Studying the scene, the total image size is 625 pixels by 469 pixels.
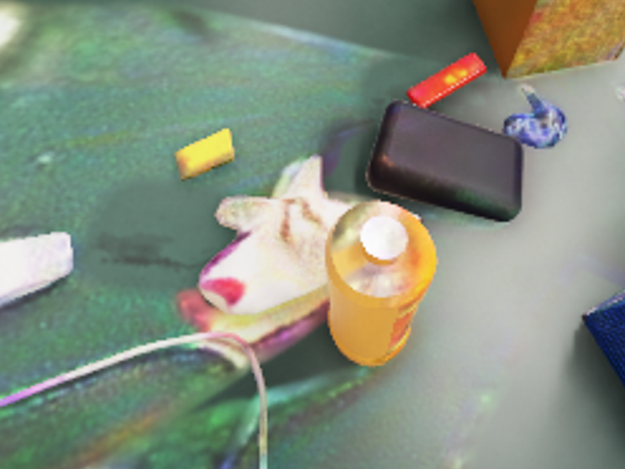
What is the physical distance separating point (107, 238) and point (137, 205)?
3.6 centimetres

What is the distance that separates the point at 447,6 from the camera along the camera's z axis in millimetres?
671

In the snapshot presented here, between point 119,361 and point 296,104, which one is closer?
point 119,361

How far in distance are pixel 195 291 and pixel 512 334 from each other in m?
0.26

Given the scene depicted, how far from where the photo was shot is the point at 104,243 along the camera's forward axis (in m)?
0.58

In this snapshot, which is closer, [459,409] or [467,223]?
[459,409]

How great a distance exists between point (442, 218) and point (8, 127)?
1.244ft

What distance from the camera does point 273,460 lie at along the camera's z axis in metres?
0.51

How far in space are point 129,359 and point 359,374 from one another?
176 mm

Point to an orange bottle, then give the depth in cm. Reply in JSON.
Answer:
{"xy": [376, 334], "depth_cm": 44.6}

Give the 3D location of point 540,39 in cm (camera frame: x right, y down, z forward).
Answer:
(20.4, -17.5, 58.5)

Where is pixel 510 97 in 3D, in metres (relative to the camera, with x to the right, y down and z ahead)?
(0.190, -0.132, 0.631)

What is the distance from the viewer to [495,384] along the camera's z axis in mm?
529

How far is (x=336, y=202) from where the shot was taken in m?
0.58

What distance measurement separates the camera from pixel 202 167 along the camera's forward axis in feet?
1.95

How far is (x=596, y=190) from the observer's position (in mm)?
594

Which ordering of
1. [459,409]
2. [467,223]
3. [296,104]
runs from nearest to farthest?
1. [459,409]
2. [467,223]
3. [296,104]

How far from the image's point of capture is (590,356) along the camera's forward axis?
0.54m
